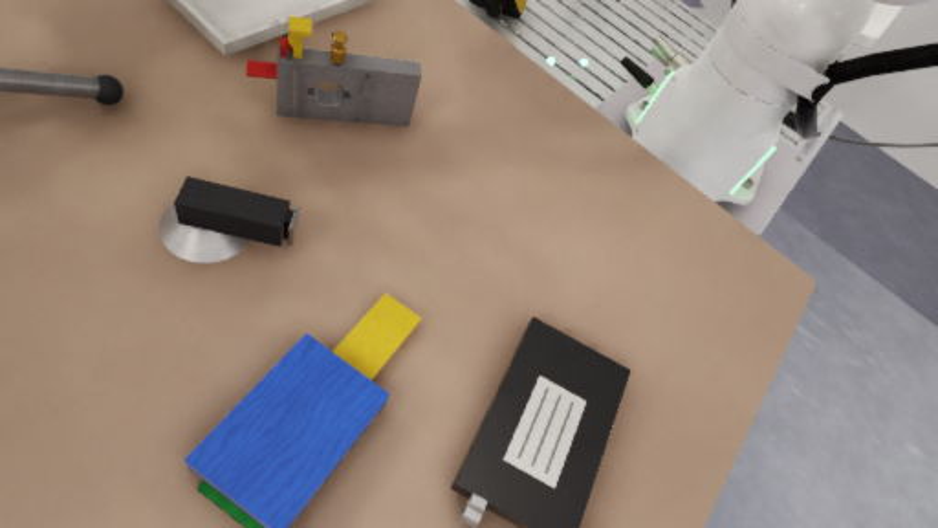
breadth of the flash gun seen at <198, 231> = 4.8 cm
the flash gun seen at <198, 231> real-world length = 8.7 cm
the rectangular block seen at <299, 398> depth value = 33.6 cm
